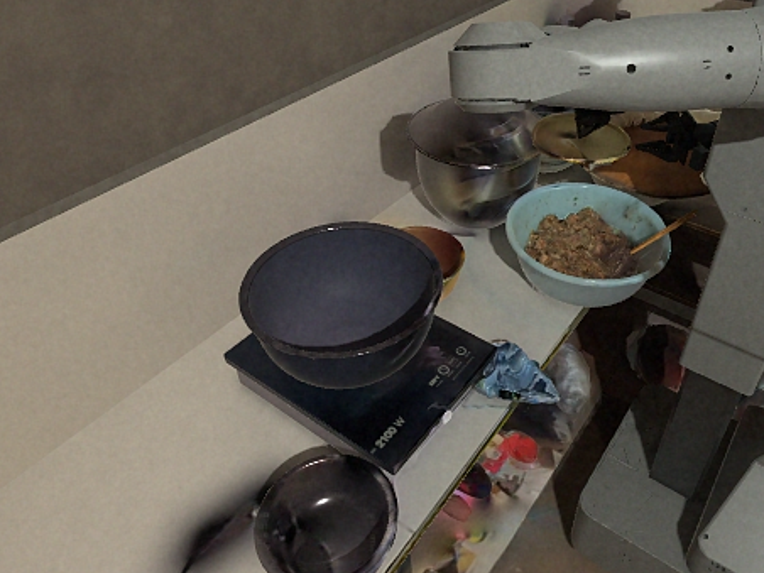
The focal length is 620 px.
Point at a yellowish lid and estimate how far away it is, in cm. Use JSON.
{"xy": [556, 134], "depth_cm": 131.4}
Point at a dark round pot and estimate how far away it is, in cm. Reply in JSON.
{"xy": [315, 327], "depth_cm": 113.9}
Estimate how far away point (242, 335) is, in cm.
123.8
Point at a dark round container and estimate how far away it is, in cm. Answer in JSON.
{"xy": [315, 528], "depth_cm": 92.9}
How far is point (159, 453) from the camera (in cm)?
102.7
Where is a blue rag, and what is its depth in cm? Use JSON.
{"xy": [497, 377], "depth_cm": 112.6}
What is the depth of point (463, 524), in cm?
175.7
